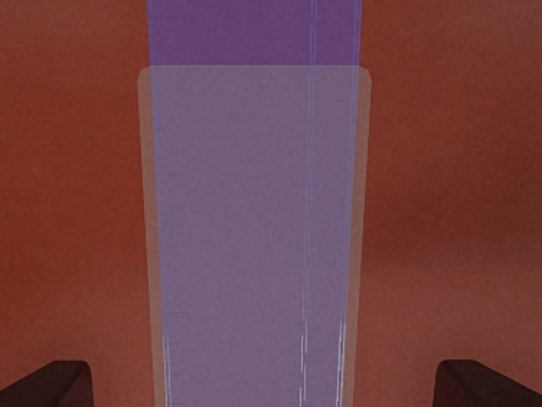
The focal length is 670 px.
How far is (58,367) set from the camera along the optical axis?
73 mm

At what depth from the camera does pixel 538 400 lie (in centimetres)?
6.5

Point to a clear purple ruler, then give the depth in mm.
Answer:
(244, 72), 92 mm

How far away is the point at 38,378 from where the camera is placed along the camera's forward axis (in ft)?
0.23

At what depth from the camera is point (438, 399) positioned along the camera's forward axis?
0.08 m

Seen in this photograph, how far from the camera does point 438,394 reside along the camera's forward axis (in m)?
0.08
